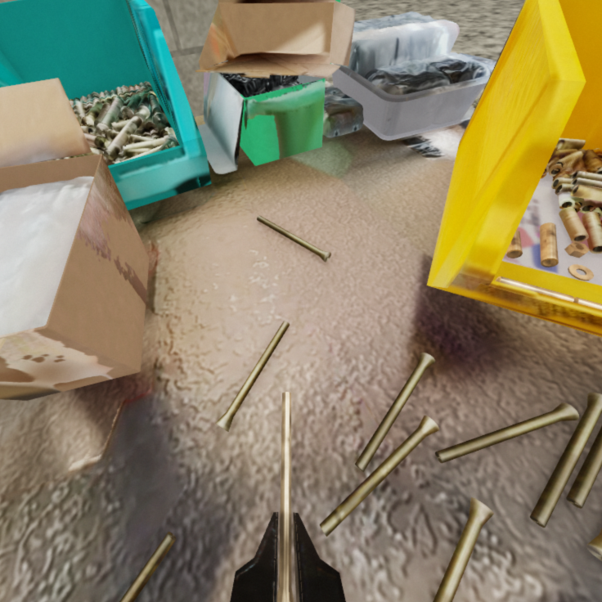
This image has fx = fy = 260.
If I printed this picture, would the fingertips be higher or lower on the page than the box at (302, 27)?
In the picture, the fingertips appear lower than the box at (302, 27).
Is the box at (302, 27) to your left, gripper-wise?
no
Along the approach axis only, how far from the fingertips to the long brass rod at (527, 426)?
That'd be 1.3 centimetres.
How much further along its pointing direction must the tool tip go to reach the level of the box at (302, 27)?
Approx. 14.3 centimetres.
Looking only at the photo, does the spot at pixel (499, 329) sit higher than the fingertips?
Yes.
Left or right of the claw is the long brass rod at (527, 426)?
Right!
